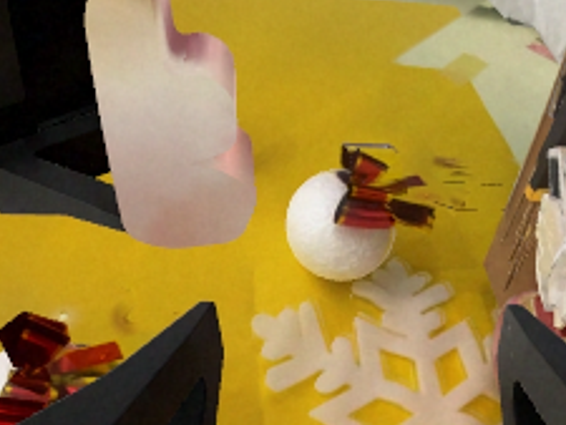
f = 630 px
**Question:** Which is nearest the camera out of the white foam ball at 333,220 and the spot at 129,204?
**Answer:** the spot at 129,204

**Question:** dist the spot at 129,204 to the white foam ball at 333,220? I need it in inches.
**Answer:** roughly 15.6in

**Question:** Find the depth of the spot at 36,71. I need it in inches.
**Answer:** roughly 7.8in

